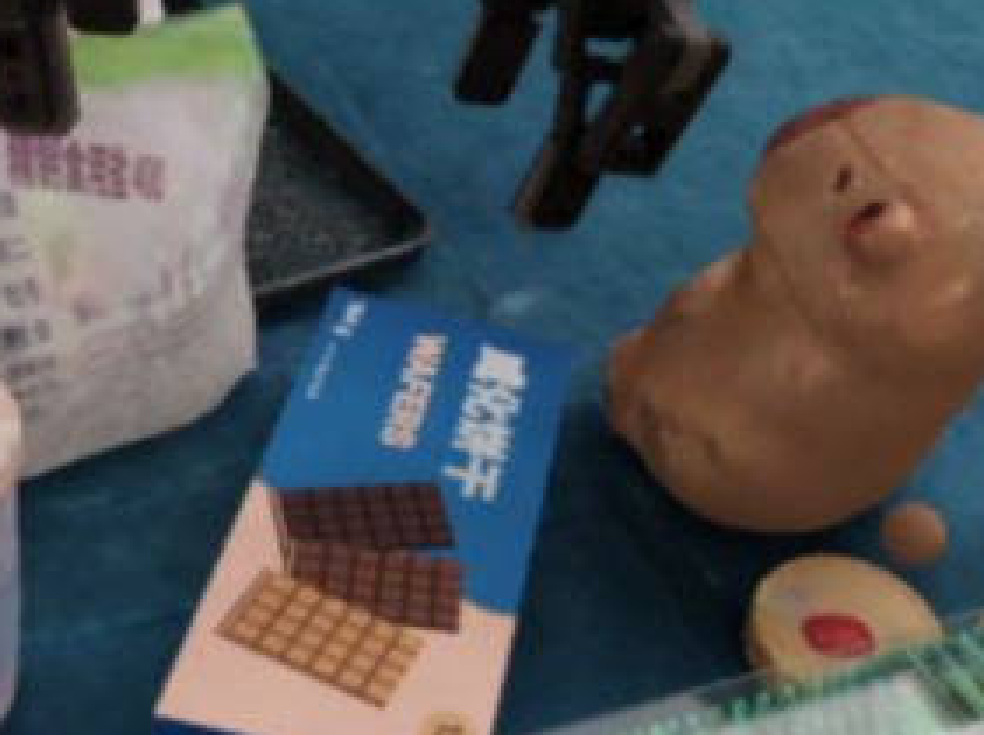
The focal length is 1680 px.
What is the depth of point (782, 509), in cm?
63.1
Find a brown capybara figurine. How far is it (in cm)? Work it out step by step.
Location: (824, 365)
Endpoints: (749, 226), (972, 398)
Span in the image = √((972 - 749)² + (398 - 226)²) = 282 px
Actual span ≈ 10.4 cm
Depth = focal length × actual span / span in the image = 1680 × 10.4 / 282 = 62.0 cm
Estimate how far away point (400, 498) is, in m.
0.58
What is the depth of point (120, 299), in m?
0.58
